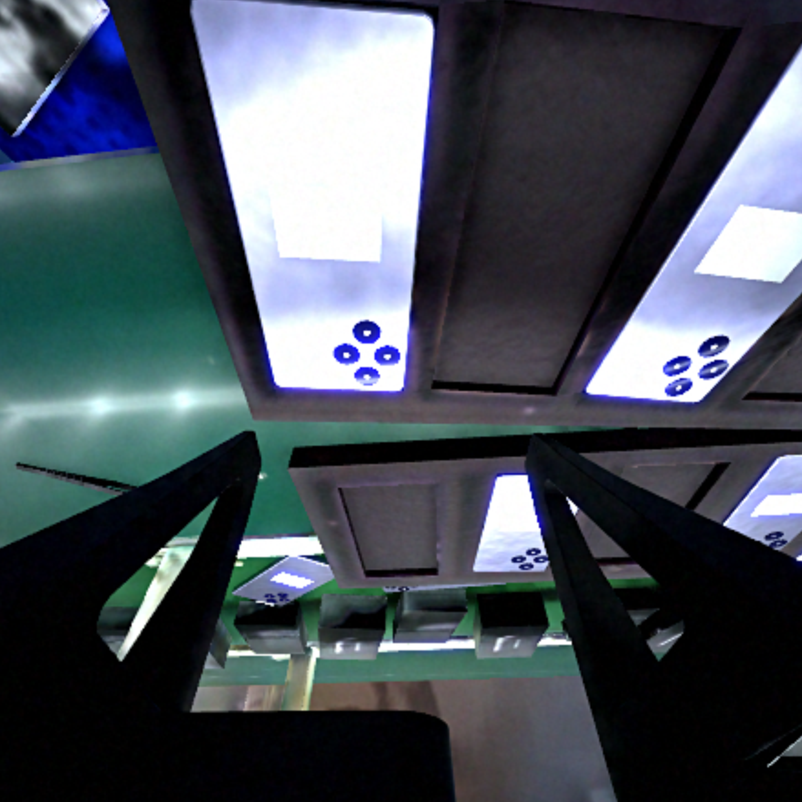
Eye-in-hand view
distance from camera to the spot at (492, 17)?
11.1 cm

I'm aiming for the spot at (488, 263): left or right from here?
Right

Before grasping the spot at (492, 17), what lateral and vertical alignment move is needed?
3.1 cm to the right / 11.6 cm up

How far is the spot at (103, 379) beyond where the jaws currently end, along the gripper axis?
11.4 cm

Tell me how much farther the gripper must advance to line up with the spot at (488, 263).
8.5 cm

